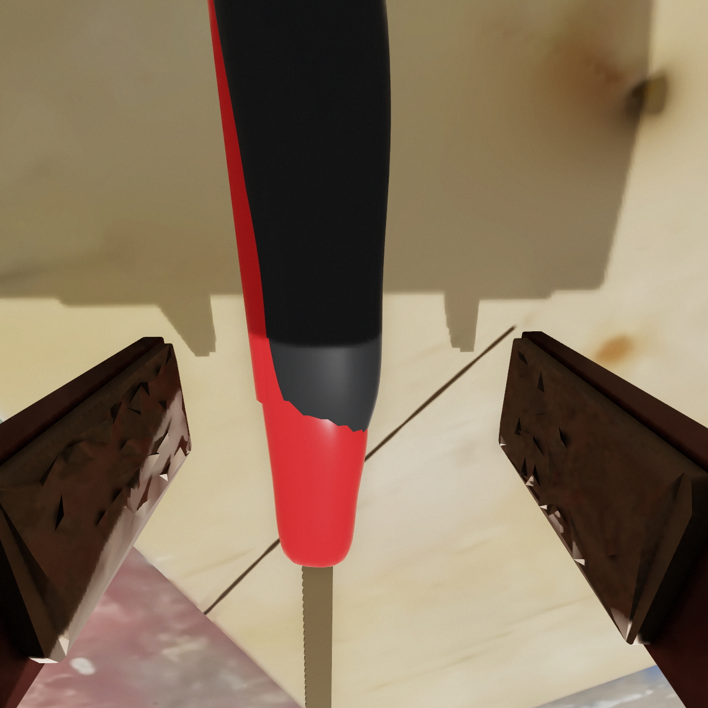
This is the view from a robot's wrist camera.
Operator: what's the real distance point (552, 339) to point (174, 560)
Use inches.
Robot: Around 5.1 inches.
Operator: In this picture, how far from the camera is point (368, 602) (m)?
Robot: That's 0.135 metres.
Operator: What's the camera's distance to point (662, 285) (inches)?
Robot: Around 3.9 inches.
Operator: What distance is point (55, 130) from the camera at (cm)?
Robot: 8.2 centimetres, roughly.
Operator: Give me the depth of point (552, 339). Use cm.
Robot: Close to 6.6 centimetres.
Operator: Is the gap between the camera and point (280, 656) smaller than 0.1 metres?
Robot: No
